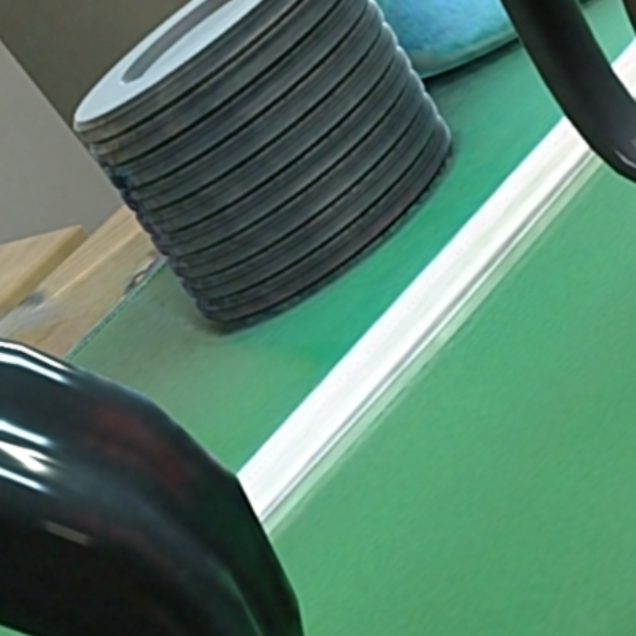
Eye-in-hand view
(1) between point (334, 486) and point (116, 266) which is further from camera
Format: JSON
Solution: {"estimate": "point (116, 266)"}
(2) between point (226, 312) and point (566, 360) which is further from camera
Format: JSON
Solution: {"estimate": "point (226, 312)"}
(3) between point (395, 302) and point (488, 415) which is further from camera
Format: JSON
Solution: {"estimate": "point (395, 302)"}
(4) What is the depth value of point (431, 523)? [inches] Format: JSON
Solution: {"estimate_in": 20.4}
(5) Distance, point (431, 523) to point (566, 360)? [inches] Format: JSON
Solution: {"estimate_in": 3.0}
(6) Now find how far point (226, 312) is from point (334, 486). [inches] Format: JSON
Solution: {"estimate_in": 9.1}
